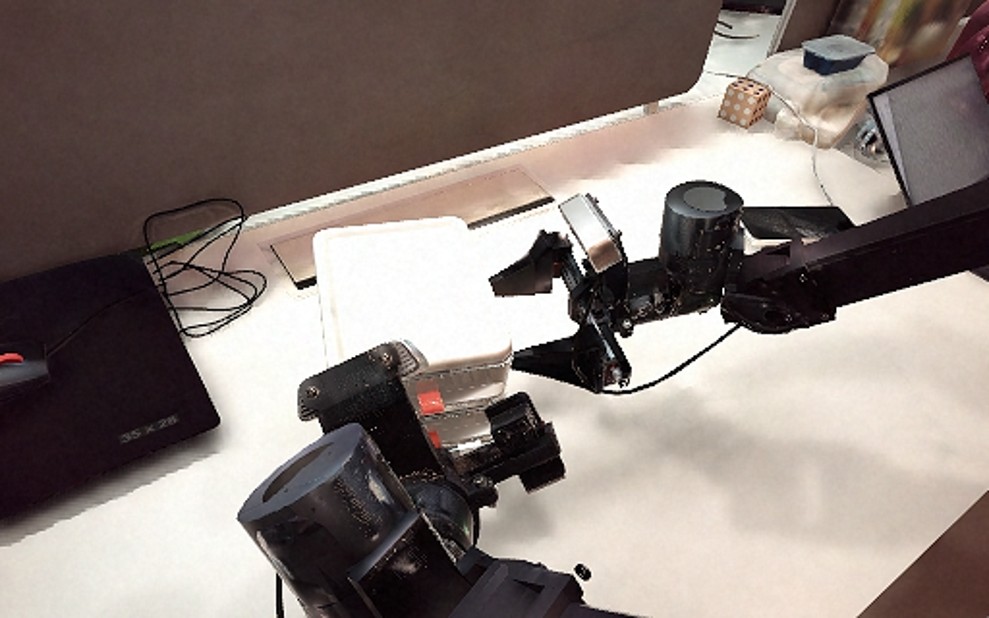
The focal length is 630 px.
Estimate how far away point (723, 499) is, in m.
0.56
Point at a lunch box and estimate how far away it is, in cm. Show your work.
Location: (818, 62)
Opposite edges: (803, 61), (857, 67)
Apparent span = sqrt((857 - 803)^2 + (67 - 61)^2) = 54 px
Real span: about 9.8 cm
Depth = focal length * real span / apparent span = 630 * 9.8 / 54 = 114.3 cm
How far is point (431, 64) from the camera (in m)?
0.79
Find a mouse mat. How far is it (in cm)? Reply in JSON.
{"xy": [141, 367], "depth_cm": 59.7}
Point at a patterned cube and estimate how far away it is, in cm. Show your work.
Location: (738, 99)
Opposite edges: (724, 96), (764, 111)
Apparent span = sqrt((764 - 724)^2 + (111 - 96)^2) = 43 px
Real span: about 7.7 cm
Depth = focal length * real span / apparent span = 630 * 7.7 / 43 = 112.8 cm
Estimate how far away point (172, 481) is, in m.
0.54
